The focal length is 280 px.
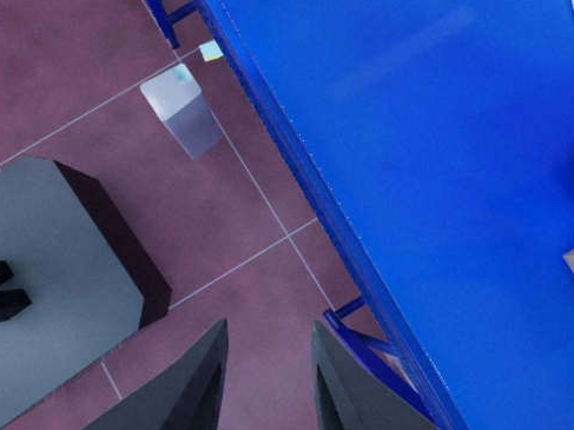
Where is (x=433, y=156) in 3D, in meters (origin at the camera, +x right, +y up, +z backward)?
(0.115, 0.045, -0.241)

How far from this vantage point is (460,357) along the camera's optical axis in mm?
215

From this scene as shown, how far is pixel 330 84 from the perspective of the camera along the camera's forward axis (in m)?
0.247

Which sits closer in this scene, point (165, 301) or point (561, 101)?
point (561, 101)

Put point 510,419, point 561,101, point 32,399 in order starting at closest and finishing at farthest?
1. point 510,419
2. point 561,101
3. point 32,399

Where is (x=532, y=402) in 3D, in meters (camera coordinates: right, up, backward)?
(0.181, -0.141, -0.212)

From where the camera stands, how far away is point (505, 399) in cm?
21.2

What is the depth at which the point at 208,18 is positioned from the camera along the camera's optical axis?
273 millimetres

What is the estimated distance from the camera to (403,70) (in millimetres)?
252

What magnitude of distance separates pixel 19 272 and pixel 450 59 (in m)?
1.039

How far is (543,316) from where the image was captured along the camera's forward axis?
22.3cm

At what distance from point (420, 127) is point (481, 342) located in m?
0.173

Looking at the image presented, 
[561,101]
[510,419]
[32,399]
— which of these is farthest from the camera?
[32,399]

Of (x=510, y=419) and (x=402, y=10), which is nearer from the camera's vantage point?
(x=510, y=419)

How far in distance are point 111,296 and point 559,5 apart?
0.934 metres

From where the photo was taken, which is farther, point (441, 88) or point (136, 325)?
point (136, 325)

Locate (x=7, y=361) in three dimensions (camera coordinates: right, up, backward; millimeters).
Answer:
(-760, -399, -686)

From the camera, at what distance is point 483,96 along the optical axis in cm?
25.1

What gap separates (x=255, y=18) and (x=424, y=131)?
0.560 ft

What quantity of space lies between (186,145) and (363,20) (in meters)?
0.715

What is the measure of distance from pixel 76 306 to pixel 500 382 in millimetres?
905

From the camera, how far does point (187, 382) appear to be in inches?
2.31

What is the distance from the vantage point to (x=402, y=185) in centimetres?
23.5
